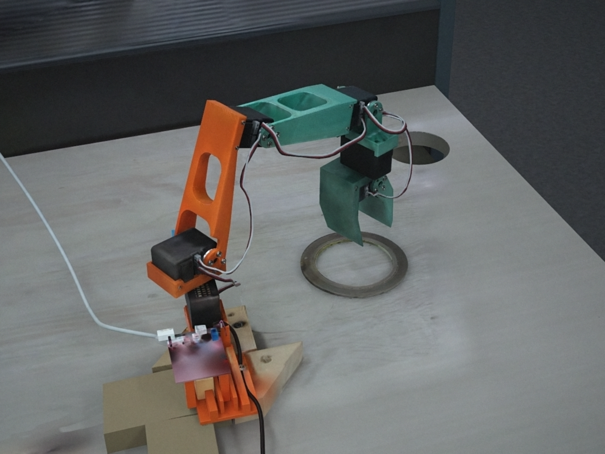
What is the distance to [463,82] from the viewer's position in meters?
2.85

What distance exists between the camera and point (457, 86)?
9.288 ft

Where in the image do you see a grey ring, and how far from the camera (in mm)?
(399, 275), 931 mm

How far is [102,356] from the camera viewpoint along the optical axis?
0.85 meters

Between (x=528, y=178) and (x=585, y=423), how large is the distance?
1.70m

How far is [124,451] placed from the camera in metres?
0.76

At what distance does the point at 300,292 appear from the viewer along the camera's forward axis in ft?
3.02

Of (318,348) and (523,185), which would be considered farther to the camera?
(523,185)

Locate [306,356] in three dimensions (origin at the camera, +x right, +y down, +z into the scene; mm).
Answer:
(3, 113, 846)

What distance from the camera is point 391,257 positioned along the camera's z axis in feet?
3.14

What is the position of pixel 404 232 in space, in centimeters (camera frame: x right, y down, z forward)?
(10.4, 0.6, 99.5)

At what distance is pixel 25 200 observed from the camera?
1.05 meters

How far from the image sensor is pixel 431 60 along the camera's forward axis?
1.24 m

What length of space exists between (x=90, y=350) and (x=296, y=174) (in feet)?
1.11

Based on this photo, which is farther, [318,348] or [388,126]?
[388,126]

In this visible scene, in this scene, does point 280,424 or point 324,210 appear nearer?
point 280,424

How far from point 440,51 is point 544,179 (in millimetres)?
1264

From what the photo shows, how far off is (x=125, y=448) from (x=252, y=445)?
0.10 metres
